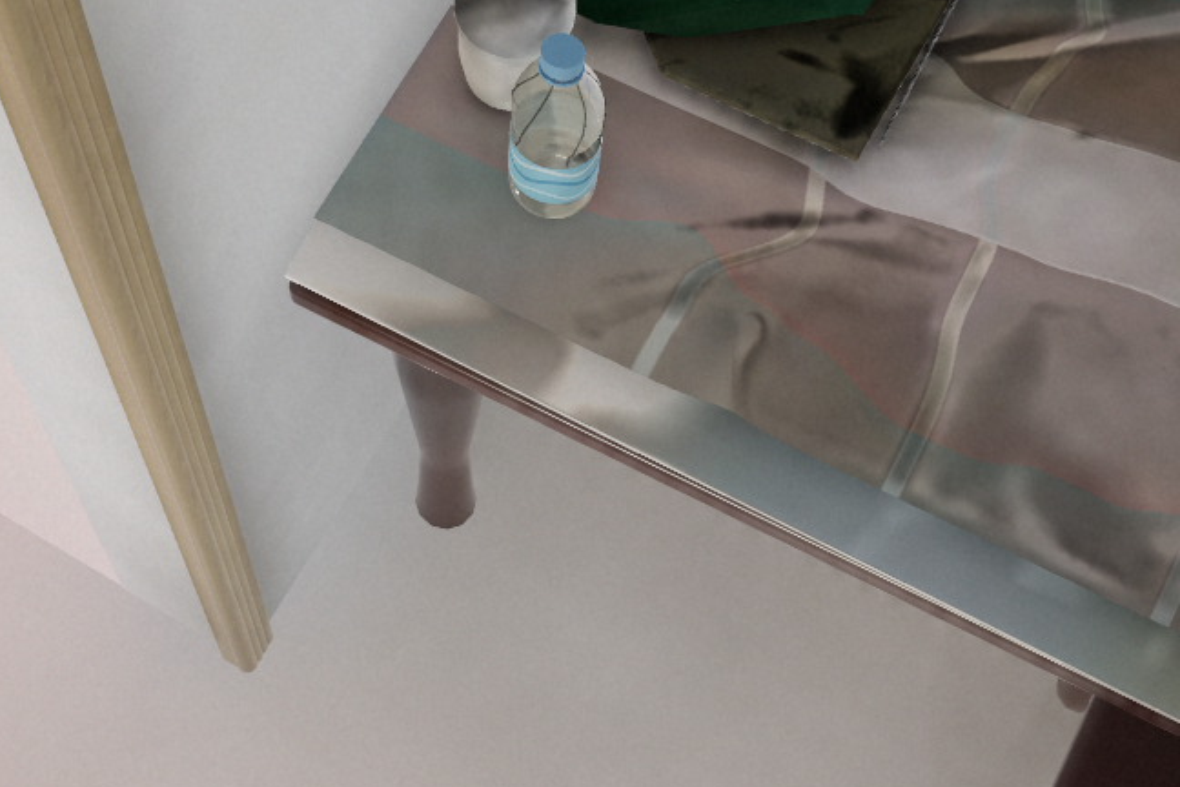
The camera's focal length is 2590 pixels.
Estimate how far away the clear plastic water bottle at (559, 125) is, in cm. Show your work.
True size ≈ 6.8 cm
Edge pixels: (510, 122), (602, 128)
Apparent size = √((602 - 510)² + (128 - 122)²) = 92 px
Depth = focal length × true size / apparent size = 2590 × 6.8 / 92 = 191.4 cm
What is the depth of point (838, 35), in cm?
202.8
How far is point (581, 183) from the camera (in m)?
1.952
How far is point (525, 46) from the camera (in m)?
1.951
